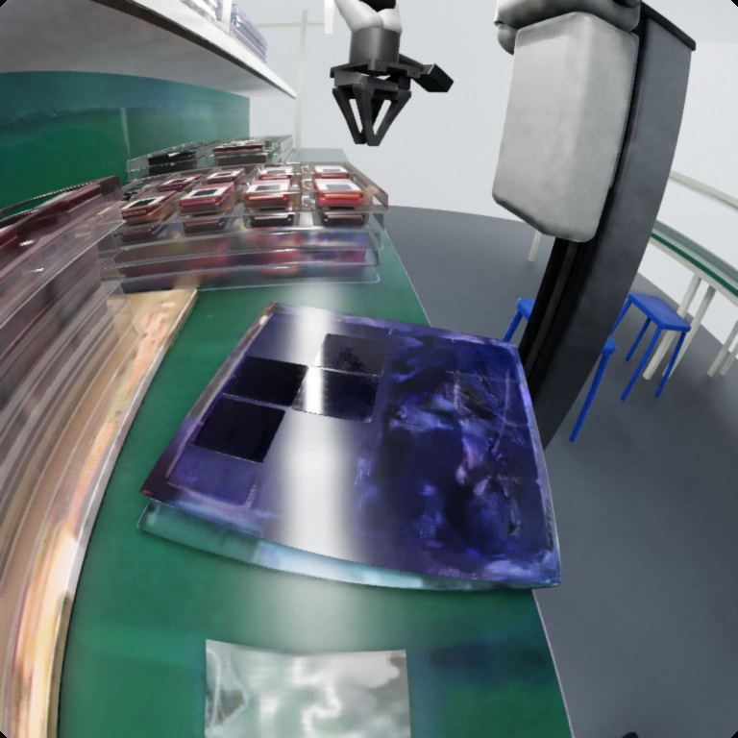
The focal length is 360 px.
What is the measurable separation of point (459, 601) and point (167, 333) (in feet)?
1.114

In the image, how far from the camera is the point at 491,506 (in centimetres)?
20.3

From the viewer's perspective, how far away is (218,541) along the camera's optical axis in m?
0.180

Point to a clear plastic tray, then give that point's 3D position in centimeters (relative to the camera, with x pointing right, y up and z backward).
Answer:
(260, 244), at (-12.8, 14.7, -39.0)

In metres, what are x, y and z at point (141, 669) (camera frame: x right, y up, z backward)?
(-0.120, -0.159, -0.113)

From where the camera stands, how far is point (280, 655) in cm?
13.4

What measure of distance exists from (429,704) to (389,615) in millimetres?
57

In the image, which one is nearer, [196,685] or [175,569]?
[196,685]

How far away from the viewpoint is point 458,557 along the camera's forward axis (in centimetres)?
17.6

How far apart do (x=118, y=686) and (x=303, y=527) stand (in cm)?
15.0

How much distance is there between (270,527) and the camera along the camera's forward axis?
0.182 meters

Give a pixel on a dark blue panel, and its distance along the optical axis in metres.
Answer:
(416, 504), 0.202 metres

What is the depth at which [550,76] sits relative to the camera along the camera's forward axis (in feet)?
0.876

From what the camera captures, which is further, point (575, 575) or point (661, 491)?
point (661, 491)

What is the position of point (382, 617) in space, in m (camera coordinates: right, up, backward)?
(0.007, -0.133, -0.159)

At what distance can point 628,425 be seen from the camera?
1338mm

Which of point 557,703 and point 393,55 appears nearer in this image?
point 557,703

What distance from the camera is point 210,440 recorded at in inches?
8.79

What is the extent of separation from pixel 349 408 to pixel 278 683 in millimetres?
187
